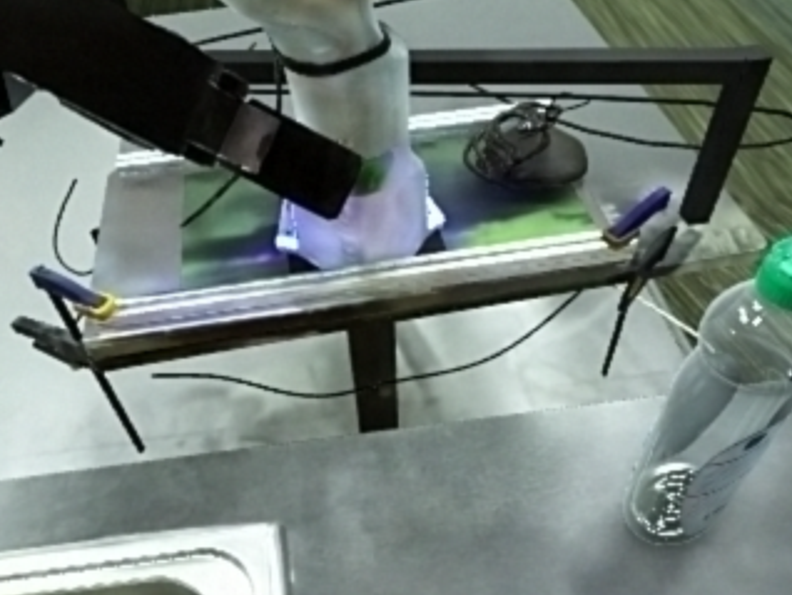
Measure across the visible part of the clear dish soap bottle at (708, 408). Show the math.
Actual size ≈ 6.5 cm
Edges: (668, 388), (772, 440)
Size in pixels = sqrt((772 - 668)^2 + (440 - 388)^2) = 116 px
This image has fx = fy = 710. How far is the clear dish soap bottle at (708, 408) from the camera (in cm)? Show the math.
Depth = focal length * actual size / size in pixels = 710 * 6.5 / 116 = 39.8 cm
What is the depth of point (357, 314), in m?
0.741
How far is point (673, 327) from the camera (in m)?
1.709
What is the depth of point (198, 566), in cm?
45.7
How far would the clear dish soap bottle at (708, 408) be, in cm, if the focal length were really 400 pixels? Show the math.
Depth = focal length * actual size / size in pixels = 400 * 6.5 / 116 = 22.4 cm
